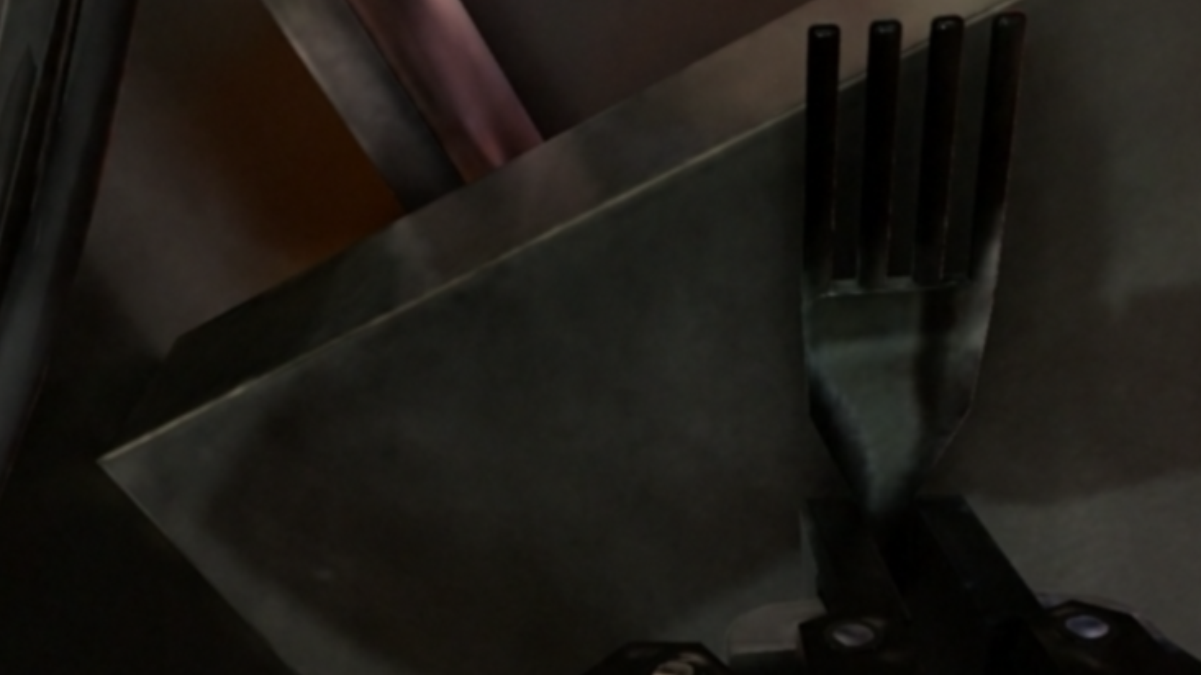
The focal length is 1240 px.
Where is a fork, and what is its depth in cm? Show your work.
Location: (900, 384)
Edge pixels: (801, 294), (991, 307)
Size in pixels = sqrt((991 - 801)^2 + (307 - 294)^2) = 190 px
Physical size ≈ 2.2 cm
Distance = focal length * physical size / size in pixels = 1240 * 2.2 / 190 = 14.4 cm
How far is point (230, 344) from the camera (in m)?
0.200
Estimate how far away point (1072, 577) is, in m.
0.196
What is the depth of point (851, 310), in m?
0.146
